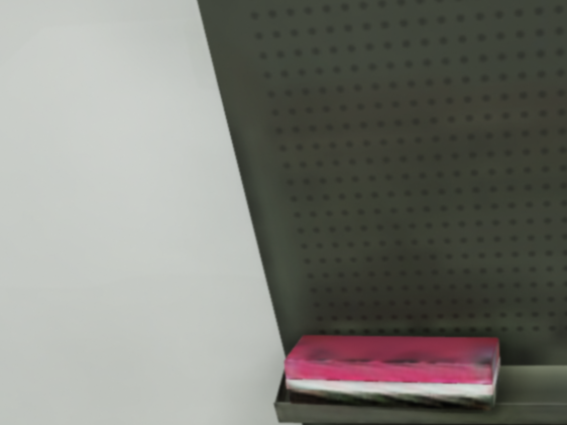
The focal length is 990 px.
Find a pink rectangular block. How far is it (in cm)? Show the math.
Pixel: (353, 373)
Edges: (284, 371), (499, 374)
Apparent span = sqrt((499 - 284)^2 + (374 - 371)^2) = 215 px
True span ≈ 13.5 cm
Distance = focal length * true span / apparent span = 990 * 13.5 / 215 = 62.2 cm
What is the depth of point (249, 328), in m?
0.681
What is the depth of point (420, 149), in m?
0.573
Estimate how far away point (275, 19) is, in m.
0.540
